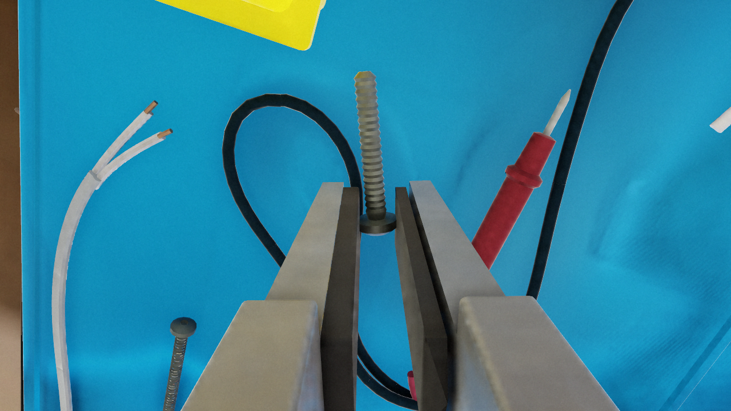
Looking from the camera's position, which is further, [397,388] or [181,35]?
[397,388]

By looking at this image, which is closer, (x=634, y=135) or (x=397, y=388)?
(x=634, y=135)

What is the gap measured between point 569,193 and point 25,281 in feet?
0.562

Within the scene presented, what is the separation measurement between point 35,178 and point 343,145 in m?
0.093

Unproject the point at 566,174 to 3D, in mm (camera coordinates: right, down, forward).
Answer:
(53, -8, 112)

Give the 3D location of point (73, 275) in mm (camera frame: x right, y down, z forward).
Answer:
(-95, 23, 138)

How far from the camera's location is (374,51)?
0.108m

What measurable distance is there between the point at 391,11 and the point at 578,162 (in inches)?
2.52

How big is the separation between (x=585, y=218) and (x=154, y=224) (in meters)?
0.128

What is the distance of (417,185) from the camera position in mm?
79

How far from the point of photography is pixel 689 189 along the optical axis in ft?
0.381

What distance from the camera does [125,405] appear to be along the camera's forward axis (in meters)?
0.157

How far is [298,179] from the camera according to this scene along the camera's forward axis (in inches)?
4.79

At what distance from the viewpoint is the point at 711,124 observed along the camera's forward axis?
4.27 inches

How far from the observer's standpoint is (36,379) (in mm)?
154

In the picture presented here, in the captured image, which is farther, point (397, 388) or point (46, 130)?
point (397, 388)

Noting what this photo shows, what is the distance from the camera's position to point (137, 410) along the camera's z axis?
0.516ft
